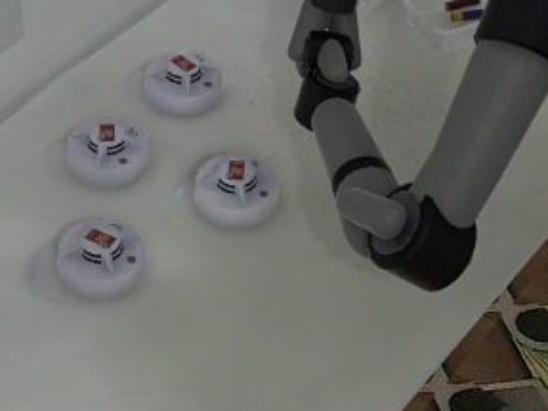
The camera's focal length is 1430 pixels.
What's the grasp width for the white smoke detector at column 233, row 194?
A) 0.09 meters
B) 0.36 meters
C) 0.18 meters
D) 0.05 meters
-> A)
